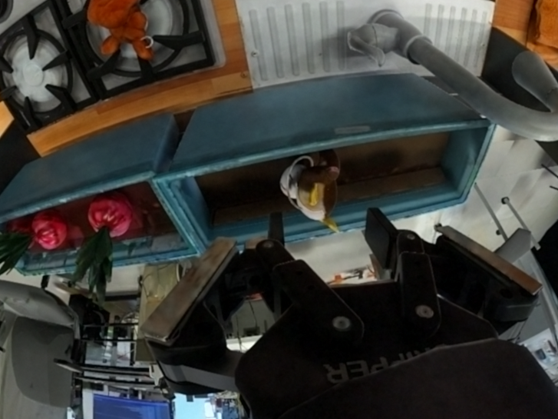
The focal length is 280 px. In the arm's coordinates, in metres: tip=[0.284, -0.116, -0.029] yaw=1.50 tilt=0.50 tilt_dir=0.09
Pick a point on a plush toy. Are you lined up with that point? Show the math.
Plush toy: pixel (315, 173)
Spot straight below the gripper: (316, 191)
Gap right in the picture: about 0.001 m
Gap up in the picture: about 0.007 m
Picture right, in the arm's axes = (cos(yaw), sin(yaw)) = (cos(1.50), sin(1.50)) = (0.071, 0.997)
Picture up, in the arm's axes = (-sin(yaw), cos(yaw)) = (-0.997, 0.071)
Move = gap right * picture right + gap up * picture up = 0.001 * (0.071, 0.997) + 0.007 * (-0.997, 0.071) = (-0.007, 0.001) m
Goal = tip + move = (0.284, -0.116) + (-0.007, 0.001) = (0.277, -0.115) m
Length of the move = sqrt((-0.007)^2 + 0.001^2) = 0.007 m
Lined up (within 0.02 m)? 0.007 < 0.02, so yes
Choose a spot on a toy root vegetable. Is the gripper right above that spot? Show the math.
Toy root vegetable: pixel (47, 231)
Spot straight below the gripper: (316, 191)
Gap right in the picture: about -0.247 m
Gap up in the picture: about -0.035 m
Picture right, in the arm's axes = (cos(yaw), sin(yaw)) = (cos(1.50), sin(1.50)) = (0.071, 0.997)
Picture up, in the arm's axes = (-sin(yaw), cos(yaw)) = (-0.997, 0.071)
Move = gap right * picture right + gap up * picture up = -0.247 * (0.071, 0.997) + (-0.035) * (-0.997, 0.071) = (0.017, -0.249) m
Goal = tip + move = (0.284, -0.116) + (0.017, -0.249) = (0.301, -0.365) m
Length of the move = sqrt(0.017^2 + (-0.249)^2) = 0.250 m
Lined up (within 0.02 m)? 0.250 >= 0.02, so no
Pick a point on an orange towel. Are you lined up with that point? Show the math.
Orange towel: pixel (549, 44)
Spot straight below the gripper: (316, 191)
Gap right in the picture: about 0.382 m
Gap up in the picture: about 0.108 m
Picture right, in the arm's axes = (cos(yaw), sin(yaw)) = (cos(1.50), sin(1.50)) = (0.071, 0.997)
Picture up, in the arm's axes = (-sin(yaw), cos(yaw)) = (-0.997, 0.071)
Move = gap right * picture right + gap up * picture up = 0.382 * (0.071, 0.997) + 0.108 * (-0.997, 0.071) = (-0.081, 0.389) m
Goal = tip + move = (0.284, -0.116) + (-0.081, 0.389) = (0.203, 0.273) m
Length of the move = sqrt((-0.081)^2 + 0.389^2) = 0.397 m
Lined up (within 0.02 m)? 0.397 >= 0.02, so no
